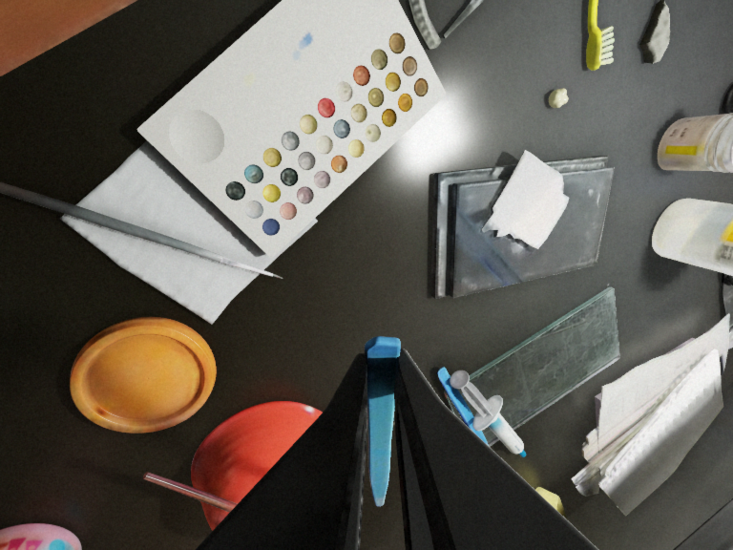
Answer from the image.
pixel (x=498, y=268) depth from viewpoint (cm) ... 27.9
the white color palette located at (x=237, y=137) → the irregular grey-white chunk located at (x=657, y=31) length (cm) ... 30.9
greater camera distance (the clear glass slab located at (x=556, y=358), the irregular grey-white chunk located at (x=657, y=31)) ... clear glass slab
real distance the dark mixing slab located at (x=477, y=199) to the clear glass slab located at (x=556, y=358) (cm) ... 20.9
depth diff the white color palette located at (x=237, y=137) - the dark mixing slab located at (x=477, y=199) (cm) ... -6.1
